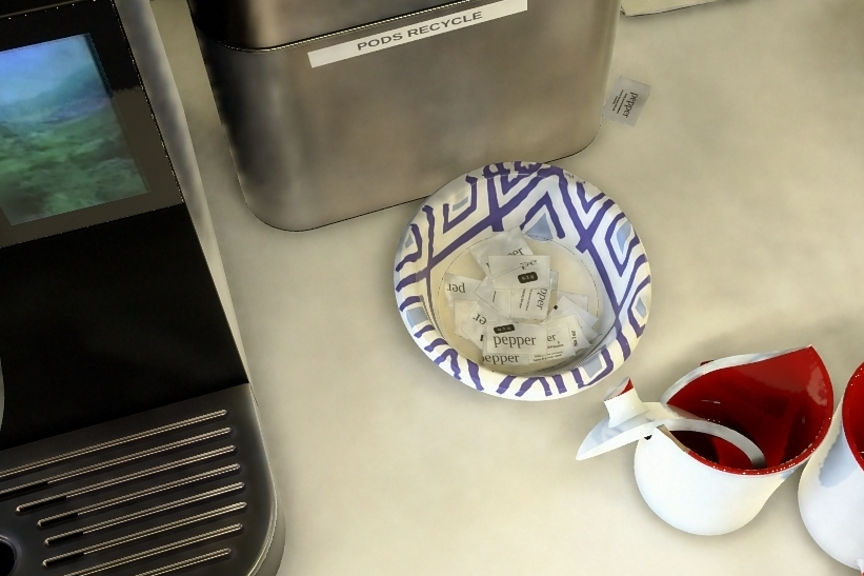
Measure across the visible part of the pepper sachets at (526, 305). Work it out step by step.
True span: about 7.9 cm
Opposite edges: (454, 321), (580, 294)
Span in pixels = sqrt((580 - 454)^2 + (321 - 294)^2) = 129 px
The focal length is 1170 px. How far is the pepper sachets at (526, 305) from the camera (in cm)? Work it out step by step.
Distance from the camera = focal length * true span / span in pixels = 1170 * 7.9 / 129 = 71.7 cm
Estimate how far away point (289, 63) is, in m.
0.595
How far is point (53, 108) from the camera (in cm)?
41.6
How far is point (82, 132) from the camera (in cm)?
43.1
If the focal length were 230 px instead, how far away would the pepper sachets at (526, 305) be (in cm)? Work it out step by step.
Distance from the camera = focal length * true span / span in pixels = 230 * 7.9 / 129 = 14.1 cm
